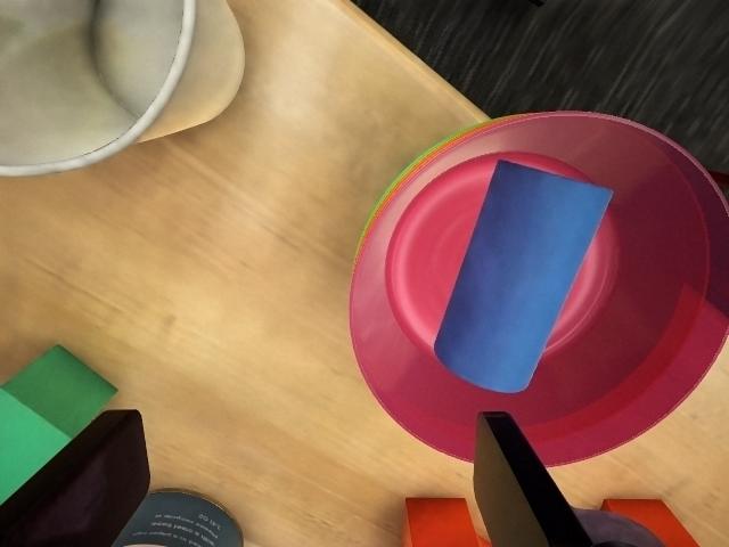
**Tell me the distance from the camera to the blue block seen at (508, 280). (in centimeters) Leave out the unit.**
14.1

**Determine the additional camera distance of pixel (147, 8) over pixel (555, 248). (in centimeters) Leave out the unit.**
2.5

**What's the z-distance of pixel (678, 440) from the camera in centimeters? Leave out the unit.**
23.8

